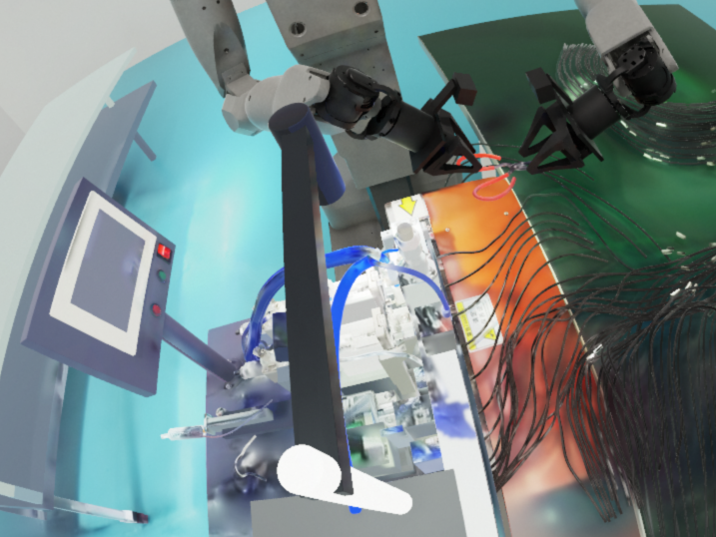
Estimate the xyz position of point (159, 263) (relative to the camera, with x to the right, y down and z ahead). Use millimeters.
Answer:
(-298, -12, 604)

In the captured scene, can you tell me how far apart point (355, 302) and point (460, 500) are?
315 millimetres

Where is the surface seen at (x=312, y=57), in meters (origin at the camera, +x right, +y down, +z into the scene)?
(-0.090, -0.422, 0.789)

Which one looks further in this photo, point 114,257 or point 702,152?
point 702,152

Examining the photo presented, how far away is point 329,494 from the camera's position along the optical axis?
193 millimetres

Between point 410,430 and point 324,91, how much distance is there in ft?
1.39

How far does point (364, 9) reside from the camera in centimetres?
88.9

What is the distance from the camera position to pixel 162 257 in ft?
2.01

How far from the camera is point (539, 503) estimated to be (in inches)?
16.49

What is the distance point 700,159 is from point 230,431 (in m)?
0.91

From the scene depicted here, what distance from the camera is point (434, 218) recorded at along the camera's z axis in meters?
0.69

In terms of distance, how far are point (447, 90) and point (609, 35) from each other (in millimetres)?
250

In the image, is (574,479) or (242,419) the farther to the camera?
(242,419)

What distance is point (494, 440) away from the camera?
0.48 m

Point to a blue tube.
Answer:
(262,306)

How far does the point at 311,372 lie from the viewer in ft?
0.78

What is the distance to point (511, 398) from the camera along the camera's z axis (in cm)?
49.7

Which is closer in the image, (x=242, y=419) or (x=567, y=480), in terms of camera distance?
(x=567, y=480)
